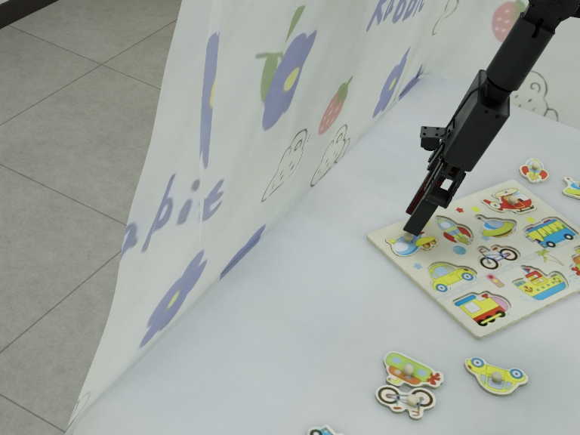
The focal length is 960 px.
whats closer to the camera the cream wooden vehicle puzzle board at (516, 263) or the spot at (84, 329)
the cream wooden vehicle puzzle board at (516, 263)
Is the camera closer to the spot at (402, 338) than to the spot at (53, 201)?
yes
Now find how far the cream wooden vehicle puzzle board at (516, 263) is from the spot at (53, 201).
1.49 m
please estimate depth for the spot at (451, 146)
1.20 m
farther from camera: the spot at (302, 340) than the spot at (90, 310)?
no
